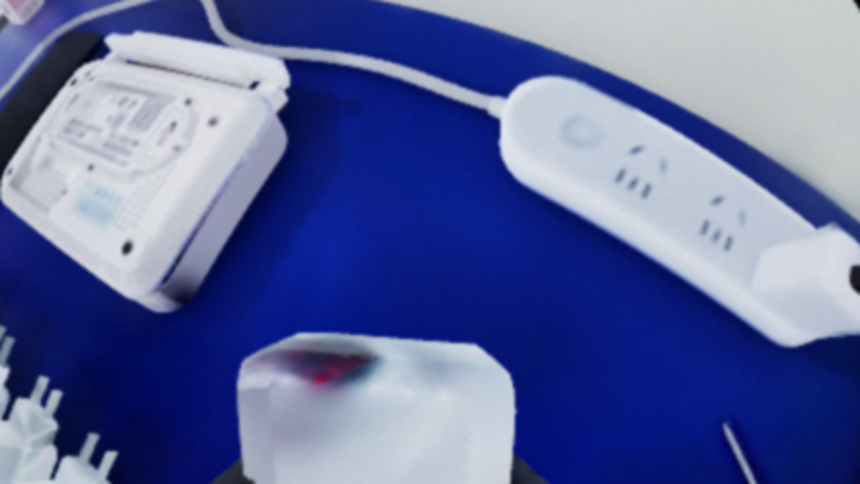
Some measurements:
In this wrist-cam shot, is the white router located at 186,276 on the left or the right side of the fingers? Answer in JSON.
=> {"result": "left"}
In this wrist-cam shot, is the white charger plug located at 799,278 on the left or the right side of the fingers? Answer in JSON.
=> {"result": "right"}
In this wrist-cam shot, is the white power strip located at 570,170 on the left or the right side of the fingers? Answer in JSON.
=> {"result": "right"}
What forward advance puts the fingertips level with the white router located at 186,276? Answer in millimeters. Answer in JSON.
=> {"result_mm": 111}
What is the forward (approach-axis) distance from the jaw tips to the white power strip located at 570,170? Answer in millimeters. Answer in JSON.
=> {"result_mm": 105}
